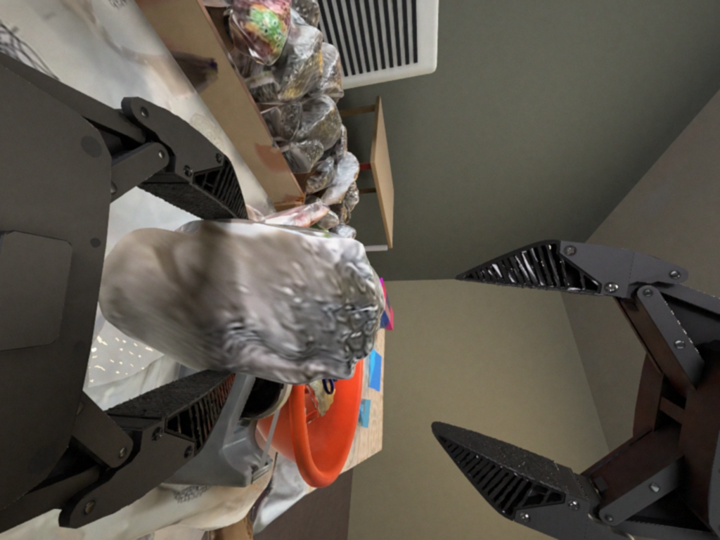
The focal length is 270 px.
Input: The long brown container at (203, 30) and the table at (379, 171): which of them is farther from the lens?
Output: Probably the table.
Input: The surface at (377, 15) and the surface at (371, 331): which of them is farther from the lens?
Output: Probably the surface at (377, 15).
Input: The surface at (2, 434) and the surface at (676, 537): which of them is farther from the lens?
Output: Probably the surface at (676, 537).
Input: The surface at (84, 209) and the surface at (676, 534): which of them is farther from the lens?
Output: Probably the surface at (676, 534).
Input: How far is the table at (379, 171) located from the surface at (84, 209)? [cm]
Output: ~187.2 cm
